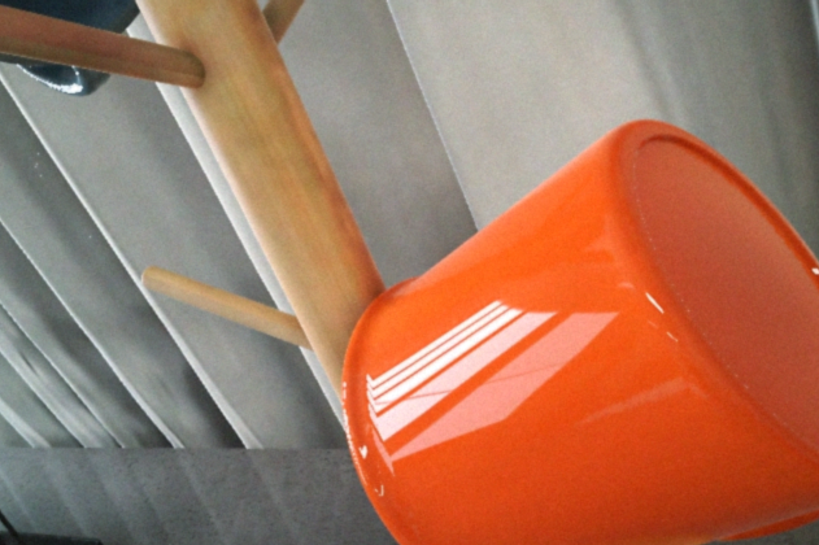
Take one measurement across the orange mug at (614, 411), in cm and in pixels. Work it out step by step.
Physical size ≈ 5.8 cm
Edge pixels: (484, 228), (708, 542)
Apparent size = sqrt((708 - 484)^2 + (542 - 228)^2) = 386 px
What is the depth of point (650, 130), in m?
0.10
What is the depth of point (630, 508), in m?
0.09
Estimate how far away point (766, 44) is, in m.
0.24
